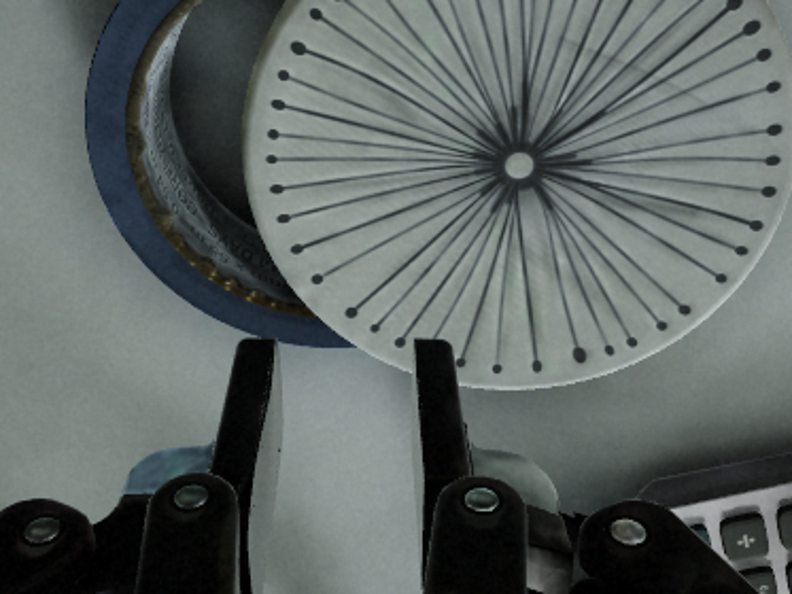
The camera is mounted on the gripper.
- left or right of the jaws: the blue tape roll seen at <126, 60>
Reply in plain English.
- Relative to the end effector, the blue tape roll seen at <126, 60> falls on the left.
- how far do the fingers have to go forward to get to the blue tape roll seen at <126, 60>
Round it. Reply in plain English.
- Along the tool axis, the blue tape roll seen at <126, 60> sits beyond the tool tip by 4 cm.
